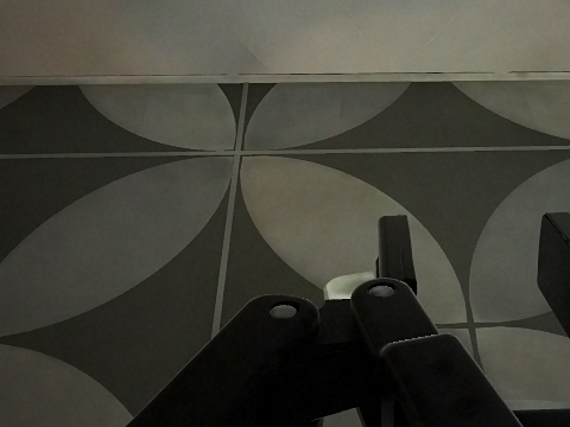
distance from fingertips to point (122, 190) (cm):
22.9
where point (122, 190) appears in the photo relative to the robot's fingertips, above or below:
above
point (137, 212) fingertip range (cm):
21.4
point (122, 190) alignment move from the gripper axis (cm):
left 14.9; down 4.7
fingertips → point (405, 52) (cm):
24.3
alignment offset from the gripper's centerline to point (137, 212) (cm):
left 13.9; down 5.4
